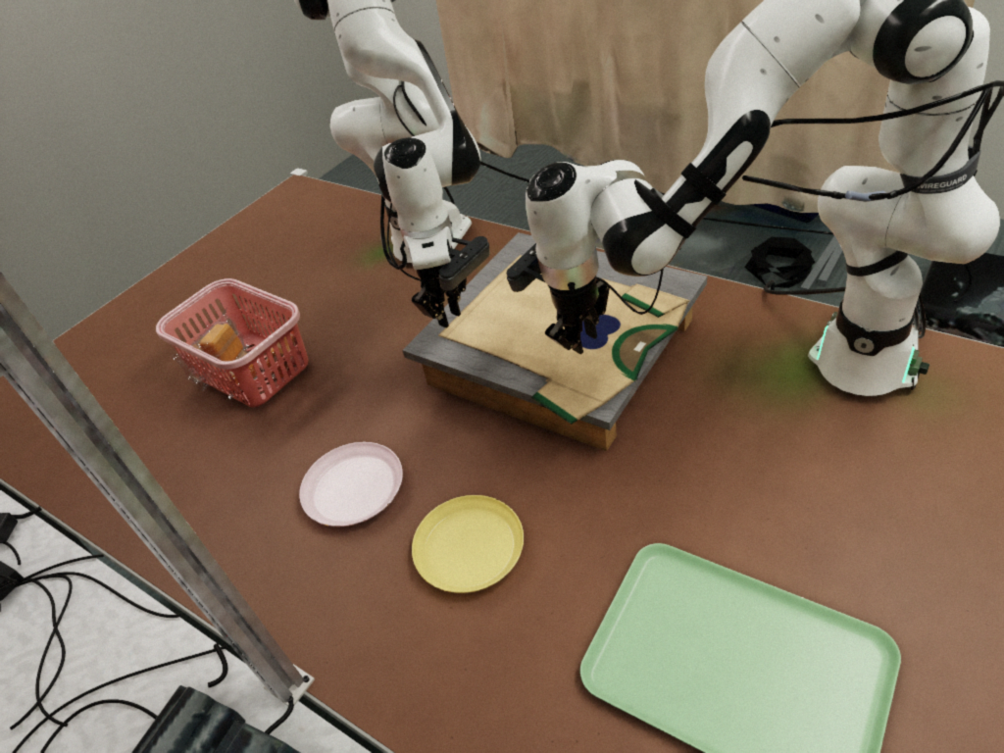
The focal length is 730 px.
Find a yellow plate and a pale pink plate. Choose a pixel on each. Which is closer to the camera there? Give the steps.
Yellow plate: at (471, 555), depth ≈ 120.8 cm
Pale pink plate: at (348, 473), depth ≈ 137.4 cm
Depths: 120.8 < 137.4
Closer: yellow plate
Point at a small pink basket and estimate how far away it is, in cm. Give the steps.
Pixel: (175, 321)
Edge pixels: (197, 292), (290, 381)
Size in pixels = √((290 - 197)² + (381 - 292)²) = 129 px
True size ≈ 29.5 cm
Distance = focal length × true size / size in pixels = 730 × 29.5 / 129 = 166.9 cm
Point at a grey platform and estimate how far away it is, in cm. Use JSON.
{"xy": [450, 373], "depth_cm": 140.6}
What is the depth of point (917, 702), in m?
0.959
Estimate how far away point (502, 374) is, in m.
1.359
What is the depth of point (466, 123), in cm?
232.8
